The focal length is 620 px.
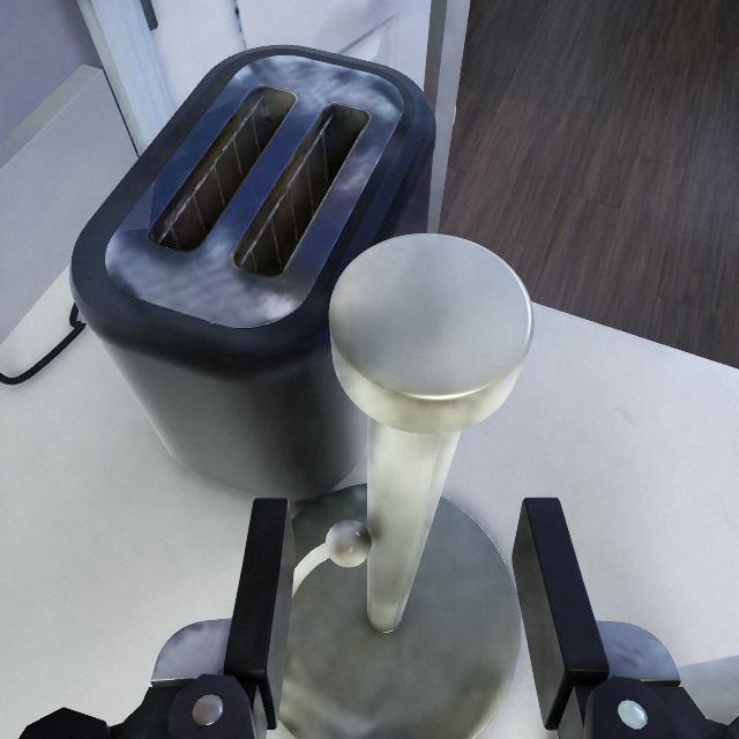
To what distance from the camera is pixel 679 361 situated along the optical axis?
49.7 centimetres

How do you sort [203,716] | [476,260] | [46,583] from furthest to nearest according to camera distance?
[46,583], [476,260], [203,716]

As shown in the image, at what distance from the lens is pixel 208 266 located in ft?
0.992

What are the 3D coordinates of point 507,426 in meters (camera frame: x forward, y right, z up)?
(0.469, 0.104, -0.043)

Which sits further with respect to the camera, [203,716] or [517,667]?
[517,667]

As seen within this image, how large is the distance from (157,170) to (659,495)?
391 mm

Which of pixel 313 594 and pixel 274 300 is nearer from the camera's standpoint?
pixel 274 300

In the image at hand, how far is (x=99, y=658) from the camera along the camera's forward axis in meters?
0.389

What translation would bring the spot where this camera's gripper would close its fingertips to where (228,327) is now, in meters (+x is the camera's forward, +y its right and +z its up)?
(0.148, -0.072, 0.053)

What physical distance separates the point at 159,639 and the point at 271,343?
232 millimetres

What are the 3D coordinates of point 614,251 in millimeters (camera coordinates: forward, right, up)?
(1740, 686, 331)

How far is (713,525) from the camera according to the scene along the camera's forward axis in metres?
0.431

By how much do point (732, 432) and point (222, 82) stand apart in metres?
0.432

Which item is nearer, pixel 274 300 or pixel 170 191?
pixel 274 300

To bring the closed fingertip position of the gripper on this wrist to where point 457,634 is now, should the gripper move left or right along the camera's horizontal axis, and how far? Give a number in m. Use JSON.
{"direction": "right", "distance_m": 0.046}

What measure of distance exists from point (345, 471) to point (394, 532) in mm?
244

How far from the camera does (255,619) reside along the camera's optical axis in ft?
0.345

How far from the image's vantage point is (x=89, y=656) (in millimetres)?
389

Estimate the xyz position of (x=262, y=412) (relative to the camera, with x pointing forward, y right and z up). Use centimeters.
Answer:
(31.9, -5.5, -2.2)

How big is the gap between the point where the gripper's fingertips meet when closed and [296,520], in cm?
29.2

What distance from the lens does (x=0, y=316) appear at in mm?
494

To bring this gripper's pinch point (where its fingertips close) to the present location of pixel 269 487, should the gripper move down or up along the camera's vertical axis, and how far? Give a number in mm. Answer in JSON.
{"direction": "down", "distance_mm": 44}

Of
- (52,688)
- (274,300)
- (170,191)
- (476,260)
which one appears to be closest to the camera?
(476,260)

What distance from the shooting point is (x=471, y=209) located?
5.963 feet

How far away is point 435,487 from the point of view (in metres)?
0.160

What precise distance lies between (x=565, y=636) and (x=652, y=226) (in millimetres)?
1909

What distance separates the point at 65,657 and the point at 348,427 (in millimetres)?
228
